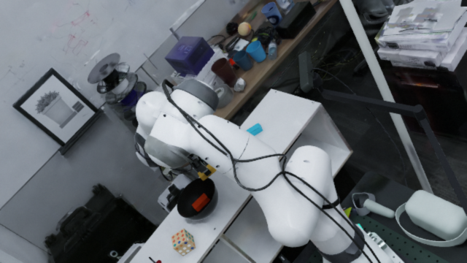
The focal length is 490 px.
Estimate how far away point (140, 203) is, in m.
2.912
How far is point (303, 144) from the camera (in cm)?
216.8
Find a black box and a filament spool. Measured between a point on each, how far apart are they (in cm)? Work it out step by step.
Black box: pixel (296, 17), depth ≈ 229.9 cm
Filament spool: pixel (120, 104), depth ≈ 243.7 cm
Difference across the image ≈ 95.6 cm
Depth difference = 243.7 − 229.9 = 13.8 cm
Straight-line distance = √(difference across the image² + depth difference²) = √(95.6² + 13.8²) = 96.6 cm
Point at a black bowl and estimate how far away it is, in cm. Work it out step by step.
Location: (192, 189)
Edges: (182, 216), (214, 184)
Span in pixels = √((214 − 182)² + (216 − 184)²) = 45 px
Physical span ≈ 17.1 cm
Depth = focal length × physical span ÷ span in pixels = 490 × 17.1 ÷ 45 = 186.2 cm
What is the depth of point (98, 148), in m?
2.659
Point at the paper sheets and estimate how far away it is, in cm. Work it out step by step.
Location: (436, 25)
Edges: (388, 21), (458, 18)
Span in pixels = √((458 − 388)² + (21 − 18)²) = 70 px
Physical span ≈ 29.9 cm
Depth = focal length × physical span ÷ span in pixels = 490 × 29.9 ÷ 70 = 209.3 cm
